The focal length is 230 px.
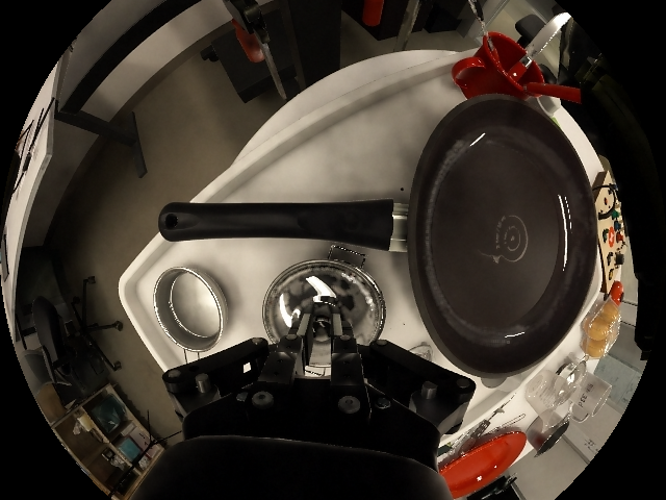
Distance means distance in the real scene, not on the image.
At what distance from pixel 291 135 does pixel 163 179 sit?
3.818 feet

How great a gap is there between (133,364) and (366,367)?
1.850 meters

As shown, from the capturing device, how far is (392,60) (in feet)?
0.695

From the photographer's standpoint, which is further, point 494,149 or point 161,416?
point 161,416

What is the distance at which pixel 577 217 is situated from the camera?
0.192 metres

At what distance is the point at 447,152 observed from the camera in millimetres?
206

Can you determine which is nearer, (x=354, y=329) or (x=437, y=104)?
(x=354, y=329)

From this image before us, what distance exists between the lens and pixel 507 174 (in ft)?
0.696

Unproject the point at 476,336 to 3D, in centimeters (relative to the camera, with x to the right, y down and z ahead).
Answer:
(17.0, 10.3, 22.3)

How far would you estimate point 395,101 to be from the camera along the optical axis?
0.212 meters

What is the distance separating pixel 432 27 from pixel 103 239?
2423 millimetres

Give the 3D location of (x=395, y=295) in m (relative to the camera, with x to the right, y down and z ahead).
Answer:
(0.065, 0.047, 0.229)

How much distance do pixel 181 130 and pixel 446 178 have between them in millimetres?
1288

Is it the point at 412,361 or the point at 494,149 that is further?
the point at 494,149

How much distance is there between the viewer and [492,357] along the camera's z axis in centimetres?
20.3

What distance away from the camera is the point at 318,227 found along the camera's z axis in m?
0.152

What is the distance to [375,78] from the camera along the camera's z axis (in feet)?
0.704
